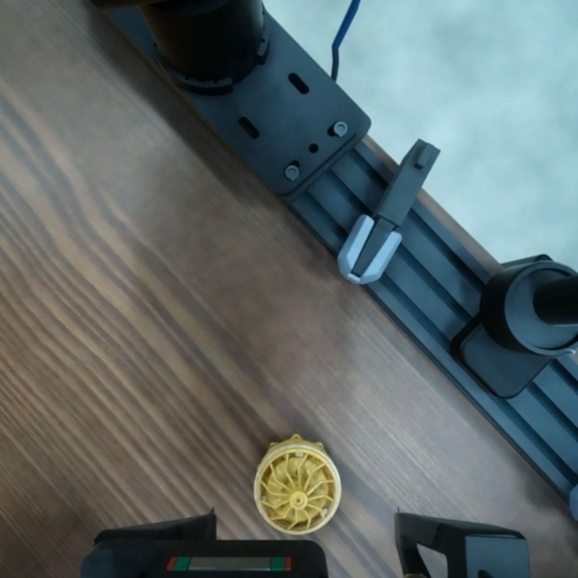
Give me the fingertip distance to the small yellow round toy located at [287, 501]. Report lengths in m.
=> 0.031 metres
Looking at the image, does the surface at [382, 249] sit to the right of the end effector? (yes/no)
=> yes
In the gripper's camera frame: up or down to point at the surface at [382, 249]?
=> up
how far is the surface at [167, 128] away from the gripper tips
Report lengths in m.
=> 0.252 metres
